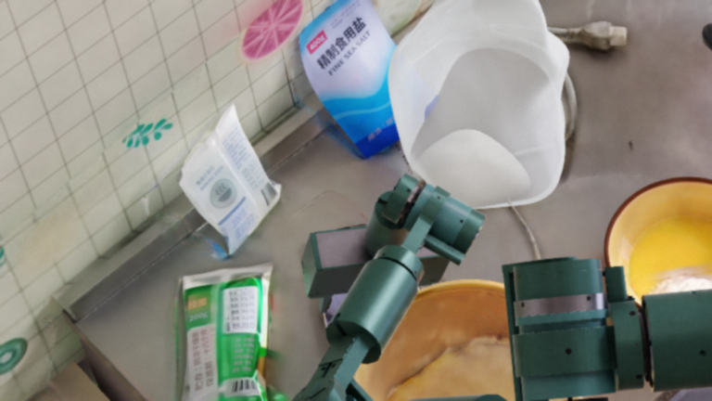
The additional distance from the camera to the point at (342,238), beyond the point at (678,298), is 1.9ft.
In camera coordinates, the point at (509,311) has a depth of 6.6ft.
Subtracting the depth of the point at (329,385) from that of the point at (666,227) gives 1.5ft.
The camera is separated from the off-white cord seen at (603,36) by 9.4ft.
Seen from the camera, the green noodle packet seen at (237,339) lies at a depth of 8.8ft.
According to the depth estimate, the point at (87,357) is 9.3ft from the camera.
